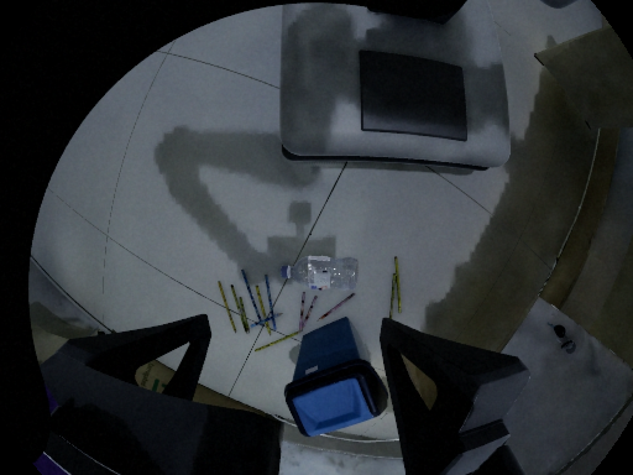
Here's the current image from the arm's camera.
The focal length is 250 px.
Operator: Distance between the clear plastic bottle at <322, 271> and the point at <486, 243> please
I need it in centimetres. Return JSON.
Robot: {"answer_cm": 49.6}
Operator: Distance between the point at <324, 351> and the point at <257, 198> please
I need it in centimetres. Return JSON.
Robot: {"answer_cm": 40.9}
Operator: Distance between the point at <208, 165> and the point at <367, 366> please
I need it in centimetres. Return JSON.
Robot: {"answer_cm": 59.9}
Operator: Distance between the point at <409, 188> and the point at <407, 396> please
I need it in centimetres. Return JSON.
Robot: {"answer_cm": 57.2}
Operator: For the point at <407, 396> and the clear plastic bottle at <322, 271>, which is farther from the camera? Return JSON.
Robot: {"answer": "clear plastic bottle at <322, 271>"}
